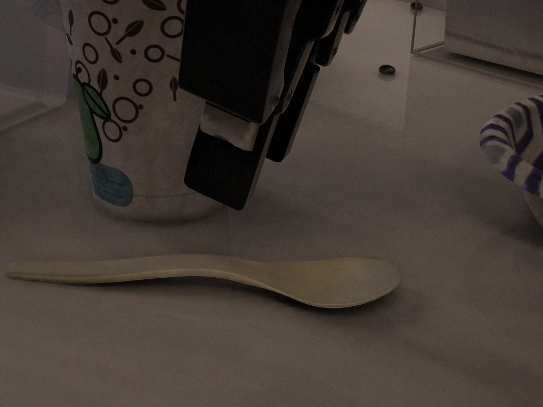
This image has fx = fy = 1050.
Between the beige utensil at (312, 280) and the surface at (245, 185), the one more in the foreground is the surface at (245, 185).
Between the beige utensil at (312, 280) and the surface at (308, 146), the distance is 144 mm.
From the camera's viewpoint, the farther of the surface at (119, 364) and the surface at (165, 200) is the surface at (165, 200).
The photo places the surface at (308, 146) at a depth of 525 mm.
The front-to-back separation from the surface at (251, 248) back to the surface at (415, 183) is 65 mm.
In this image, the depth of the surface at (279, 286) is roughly 381 mm.
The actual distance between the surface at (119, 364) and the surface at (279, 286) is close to 69 mm.
